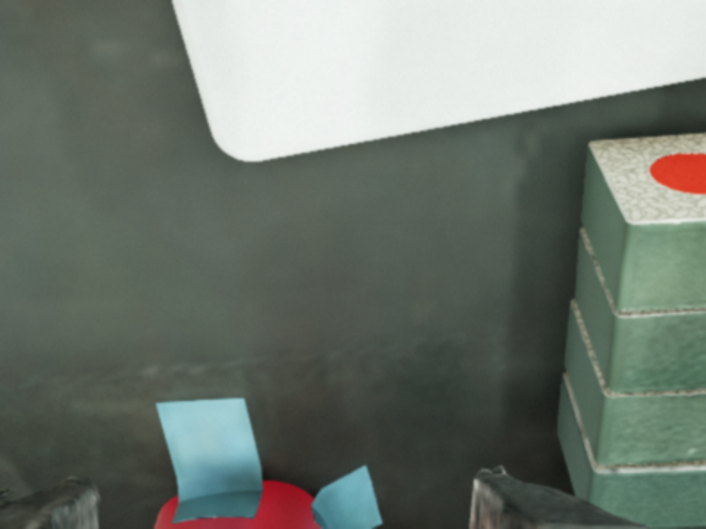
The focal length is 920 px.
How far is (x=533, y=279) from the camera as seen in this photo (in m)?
0.228

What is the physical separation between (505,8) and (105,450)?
0.162 metres

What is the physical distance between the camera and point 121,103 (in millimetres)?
200

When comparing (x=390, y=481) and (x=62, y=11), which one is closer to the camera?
(x=62, y=11)

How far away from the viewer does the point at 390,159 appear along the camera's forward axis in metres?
0.209

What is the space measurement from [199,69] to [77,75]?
0.028m

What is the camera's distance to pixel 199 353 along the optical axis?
23.9 cm

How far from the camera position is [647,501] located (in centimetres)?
21.9

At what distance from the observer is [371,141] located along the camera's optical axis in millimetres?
206

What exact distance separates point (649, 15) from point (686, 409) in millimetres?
84

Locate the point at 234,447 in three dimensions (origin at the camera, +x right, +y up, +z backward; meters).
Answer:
(-0.033, -0.052, -0.257)

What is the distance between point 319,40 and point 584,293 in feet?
0.281

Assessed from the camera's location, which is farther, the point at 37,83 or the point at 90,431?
the point at 90,431

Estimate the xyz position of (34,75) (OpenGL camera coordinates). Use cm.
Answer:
(-6.9, 4.1, -19.6)

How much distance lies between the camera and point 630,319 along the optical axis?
0.189 meters

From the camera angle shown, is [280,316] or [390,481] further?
[390,481]

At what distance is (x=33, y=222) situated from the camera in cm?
21.6

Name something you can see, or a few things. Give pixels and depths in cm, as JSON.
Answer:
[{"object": "green sushi slice", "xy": [692, 197], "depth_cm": 18.3}]
